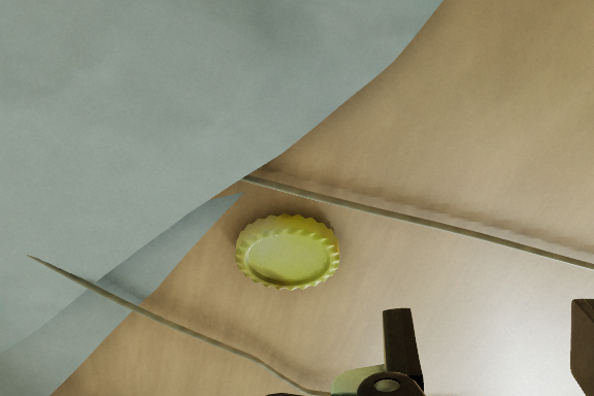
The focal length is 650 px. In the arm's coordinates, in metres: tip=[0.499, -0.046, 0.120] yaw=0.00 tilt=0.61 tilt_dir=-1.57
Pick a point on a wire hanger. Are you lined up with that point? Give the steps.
Wire hanger: pixel (534, 252)
Going straight down, the gripper lands at: (466, 216)
Error right in the picture ≈ 0.023 m
Error up in the picture ≈ -0.015 m
Picture right, in the arm's axes = (cos(yaw), sin(yaw)) = (cos(0.00), sin(0.00)) = (1.000, 0.000)
Picture up, in the arm's axes = (-sin(yaw), cos(yaw)) = (0.000, 1.000)
Move = error right × picture right + error up × picture up = 0.023 × (1.000, 0.000) + (-0.015) × (0.000, 1.000) = (0.023, -0.015) m
Target = tip + move = (0.499, -0.046) + (0.023, -0.015) = (0.522, -0.061) m
Distance to move = √(0.023² + (-0.015)²) = 0.027 m
Lined up (within 0.02 m)? 0.027 ≥ 0.02, so no
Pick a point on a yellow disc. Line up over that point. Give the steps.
Yellow disc: pixel (299, 253)
Going straight down, the gripper lands at: (466, 216)
Error right in the picture ≈ -0.052 m
Error up in the picture ≈ -0.007 m
Picture right, in the arm's axes = (cos(yaw), sin(yaw)) = (cos(0.00), sin(0.00)) = (1.000, 0.000)
Picture up, in the arm's axes = (-sin(yaw), cos(yaw)) = (0.000, 1.000)
Move = error right × picture right + error up × picture up = -0.052 × (1.000, 0.000) + (-0.007) × (0.000, 1.000) = (-0.052, -0.007) m
Target = tip + move = (0.499, -0.046) + (-0.052, -0.007) = (0.447, -0.053) m
Distance to move = √((-0.052)² + (-0.007)²) = 0.052 m
Lined up already (within 0.02 m)? 0.052 ≥ 0.02, so no
